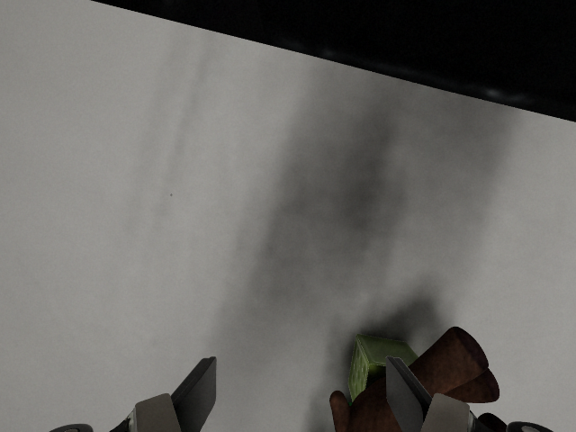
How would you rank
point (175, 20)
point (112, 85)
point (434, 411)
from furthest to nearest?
point (175, 20) > point (112, 85) > point (434, 411)

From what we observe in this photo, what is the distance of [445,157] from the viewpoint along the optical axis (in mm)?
242

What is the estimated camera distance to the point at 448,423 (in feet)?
0.201

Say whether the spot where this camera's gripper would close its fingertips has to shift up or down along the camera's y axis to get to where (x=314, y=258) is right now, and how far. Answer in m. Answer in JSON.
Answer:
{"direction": "up", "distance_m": 0.036}

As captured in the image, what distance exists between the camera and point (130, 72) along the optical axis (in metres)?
0.272

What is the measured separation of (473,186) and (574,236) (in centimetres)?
11.7

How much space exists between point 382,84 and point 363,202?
127mm

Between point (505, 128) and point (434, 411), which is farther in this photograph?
point (505, 128)

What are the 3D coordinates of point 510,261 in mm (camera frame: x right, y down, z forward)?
(235, 48, 235)

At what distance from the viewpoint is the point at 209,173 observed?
0.264m

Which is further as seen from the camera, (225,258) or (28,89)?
(28,89)

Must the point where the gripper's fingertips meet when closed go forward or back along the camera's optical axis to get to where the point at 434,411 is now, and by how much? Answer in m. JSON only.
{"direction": "back", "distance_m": 0.067}

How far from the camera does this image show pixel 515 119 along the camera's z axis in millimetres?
235

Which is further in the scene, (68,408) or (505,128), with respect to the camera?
(68,408)

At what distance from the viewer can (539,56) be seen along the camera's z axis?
23.3cm

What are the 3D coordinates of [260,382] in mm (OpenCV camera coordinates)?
(-28, 177, 258)

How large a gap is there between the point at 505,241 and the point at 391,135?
0.164 meters

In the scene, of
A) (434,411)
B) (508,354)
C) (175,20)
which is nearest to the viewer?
(434,411)

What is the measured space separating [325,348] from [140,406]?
216mm

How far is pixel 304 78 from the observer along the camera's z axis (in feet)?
0.838

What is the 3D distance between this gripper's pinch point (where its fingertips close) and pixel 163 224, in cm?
20.9

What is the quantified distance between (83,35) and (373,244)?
1.270ft

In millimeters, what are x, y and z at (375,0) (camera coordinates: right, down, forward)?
(86, -209, 226)

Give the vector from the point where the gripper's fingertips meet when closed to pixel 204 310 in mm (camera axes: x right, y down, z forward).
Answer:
(-96, 20, 131)

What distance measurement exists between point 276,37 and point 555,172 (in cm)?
35.6

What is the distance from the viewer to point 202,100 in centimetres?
26.5

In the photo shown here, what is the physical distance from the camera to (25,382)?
0.280 m
